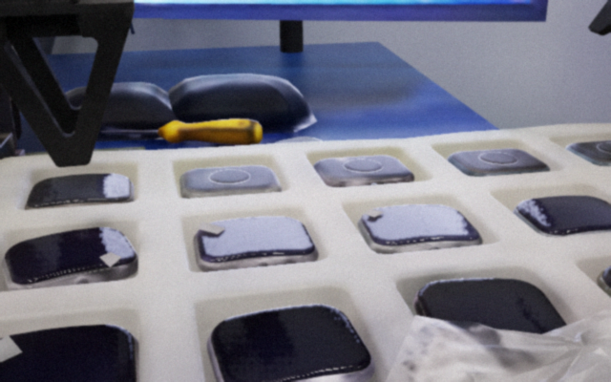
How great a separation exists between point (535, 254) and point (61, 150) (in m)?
0.206

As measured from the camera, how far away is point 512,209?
35.3 centimetres

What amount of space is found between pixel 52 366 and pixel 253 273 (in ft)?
0.259

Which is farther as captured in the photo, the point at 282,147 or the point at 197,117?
the point at 197,117

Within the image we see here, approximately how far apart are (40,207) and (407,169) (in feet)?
0.604

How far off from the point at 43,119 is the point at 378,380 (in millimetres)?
183

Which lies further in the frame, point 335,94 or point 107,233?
point 335,94

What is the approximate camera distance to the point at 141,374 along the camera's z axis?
0.689 ft

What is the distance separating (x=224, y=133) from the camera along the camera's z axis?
0.567 metres

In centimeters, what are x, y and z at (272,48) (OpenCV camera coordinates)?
(-4.6, -20.0, 100.2)

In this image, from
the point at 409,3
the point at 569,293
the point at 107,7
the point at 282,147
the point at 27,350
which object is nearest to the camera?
the point at 27,350

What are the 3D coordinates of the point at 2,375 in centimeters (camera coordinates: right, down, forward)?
(-8.9, 5.4, 21.0)

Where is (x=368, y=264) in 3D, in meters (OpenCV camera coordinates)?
(0.024, 0.028, 0.273)

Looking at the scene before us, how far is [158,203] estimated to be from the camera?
12.84 inches

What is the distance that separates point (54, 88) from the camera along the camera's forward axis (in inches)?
13.93

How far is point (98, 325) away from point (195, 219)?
0.298 ft

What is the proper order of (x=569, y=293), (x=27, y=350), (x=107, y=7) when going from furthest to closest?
1. (x=107, y=7)
2. (x=569, y=293)
3. (x=27, y=350)

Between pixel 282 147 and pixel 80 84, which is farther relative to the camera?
pixel 80 84

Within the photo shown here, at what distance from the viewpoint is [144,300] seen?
0.246 metres

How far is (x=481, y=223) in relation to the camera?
31.3 centimetres

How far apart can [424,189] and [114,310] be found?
0.165m

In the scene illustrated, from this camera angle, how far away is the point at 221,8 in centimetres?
71.7

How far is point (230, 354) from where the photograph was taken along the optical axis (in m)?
0.223
